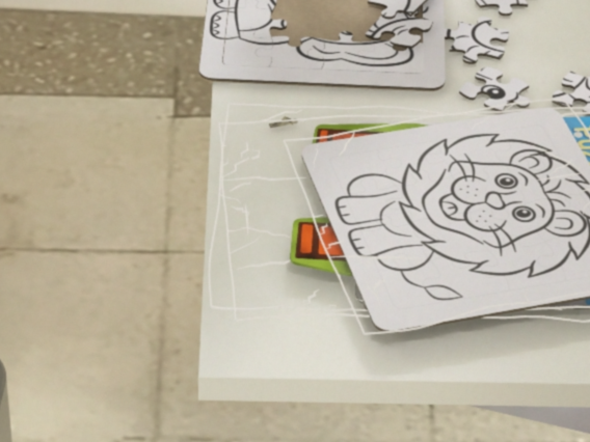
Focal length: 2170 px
Say which is more distant from the camera: the jigsaw puzzle seen at [234, 51] or the spot at [518, 309].
Answer:
jigsaw puzzle seen at [234, 51]
What's the range from the camera to the spot at [248, 72]? Report lengths in inches.
Answer:
44.8
what is distance of the spot at [407, 24] to the camera
Report lengths in inches.
Answer:
46.1
